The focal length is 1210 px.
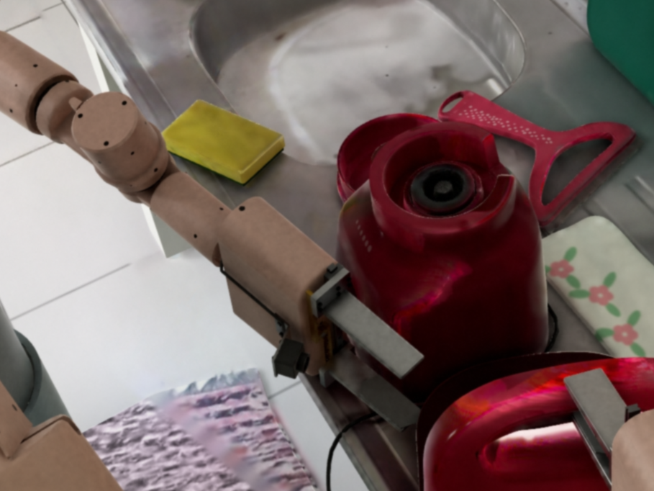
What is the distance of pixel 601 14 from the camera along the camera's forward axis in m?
1.294

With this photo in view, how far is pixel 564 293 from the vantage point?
1.104 meters

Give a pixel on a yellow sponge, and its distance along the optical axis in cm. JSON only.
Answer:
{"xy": [209, 132], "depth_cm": 126.2}

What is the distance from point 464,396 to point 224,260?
0.293 metres

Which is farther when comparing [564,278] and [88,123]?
[564,278]

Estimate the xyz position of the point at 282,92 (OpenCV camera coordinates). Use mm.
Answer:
(-54, -186, 1474)

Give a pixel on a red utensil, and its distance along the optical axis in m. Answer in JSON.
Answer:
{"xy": [549, 143], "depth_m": 1.204}

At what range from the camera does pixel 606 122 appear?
4.018 ft

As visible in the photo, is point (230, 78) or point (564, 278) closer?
point (564, 278)

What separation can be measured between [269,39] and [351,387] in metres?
0.653

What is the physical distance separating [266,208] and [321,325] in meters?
0.108

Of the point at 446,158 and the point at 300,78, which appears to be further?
the point at 300,78

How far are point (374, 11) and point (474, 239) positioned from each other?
672mm

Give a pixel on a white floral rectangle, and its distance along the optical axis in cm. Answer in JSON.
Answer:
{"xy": [618, 304], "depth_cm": 108.8}

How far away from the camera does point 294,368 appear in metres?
0.978

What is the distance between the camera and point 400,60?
1.488m

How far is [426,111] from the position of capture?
142.5 centimetres

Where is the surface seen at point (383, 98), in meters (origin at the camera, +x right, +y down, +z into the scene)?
(0.068, -0.176, 1.446)

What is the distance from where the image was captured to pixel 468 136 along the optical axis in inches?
39.45

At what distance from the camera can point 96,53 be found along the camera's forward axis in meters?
1.993
